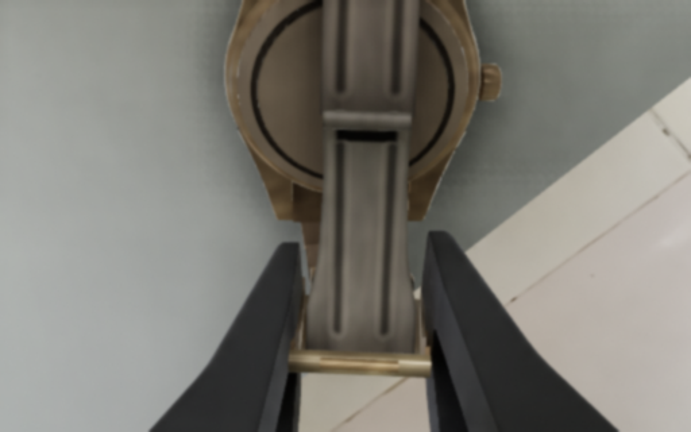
depth to the spot at [14, 142]	13.2 centimetres
depth to the spot at [508, 16]	12.2 centimetres
depth to the spot at [50, 343]	15.6 centimetres
